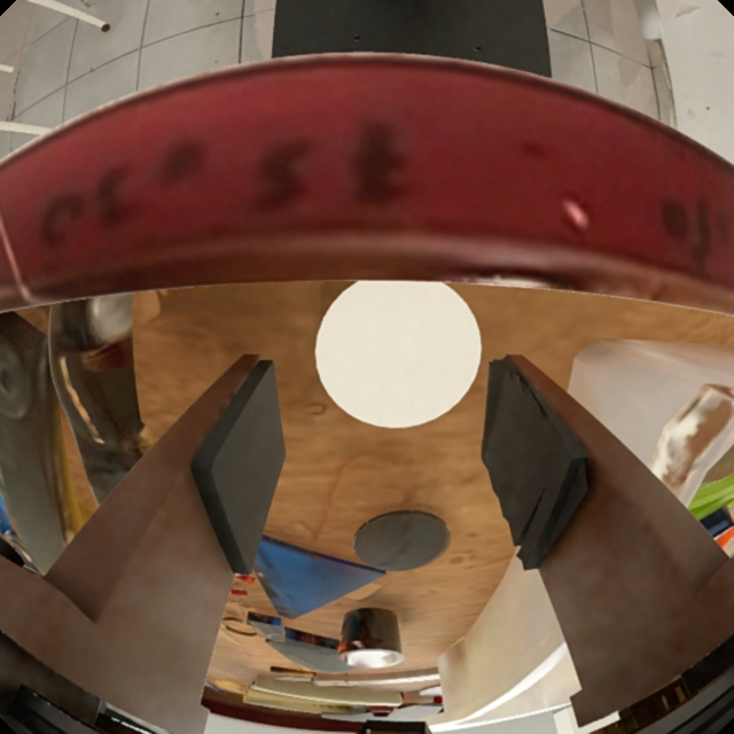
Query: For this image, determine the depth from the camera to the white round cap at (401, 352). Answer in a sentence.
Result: That's 8.4 cm.
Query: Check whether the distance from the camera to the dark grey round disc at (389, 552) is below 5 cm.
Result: no
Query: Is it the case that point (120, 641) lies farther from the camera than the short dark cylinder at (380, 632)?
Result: no
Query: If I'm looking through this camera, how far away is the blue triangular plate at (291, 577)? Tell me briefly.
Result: Close to 12.5 cm.
